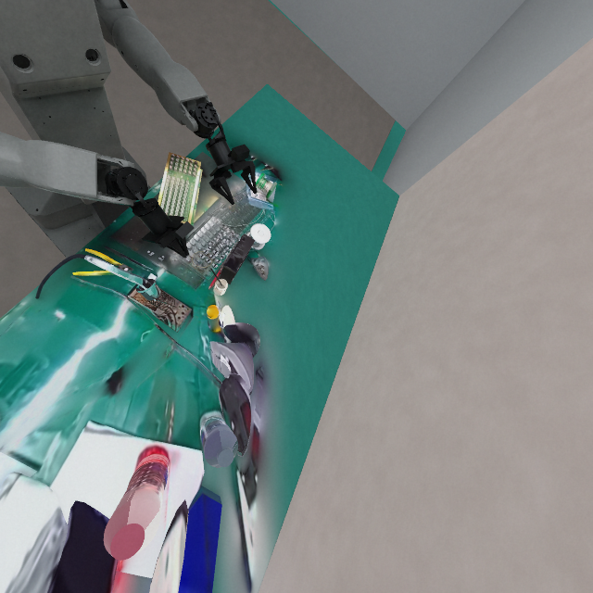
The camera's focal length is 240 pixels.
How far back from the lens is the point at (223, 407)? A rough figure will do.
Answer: Estimated at 65 cm.
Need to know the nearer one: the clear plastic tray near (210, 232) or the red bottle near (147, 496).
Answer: Going with the red bottle.
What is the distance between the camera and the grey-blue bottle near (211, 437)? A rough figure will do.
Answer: It's 48 cm away.
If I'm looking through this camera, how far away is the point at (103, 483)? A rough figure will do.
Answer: Maybe 54 cm.
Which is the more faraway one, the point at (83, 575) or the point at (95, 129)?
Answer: The point at (95, 129) is more distant.
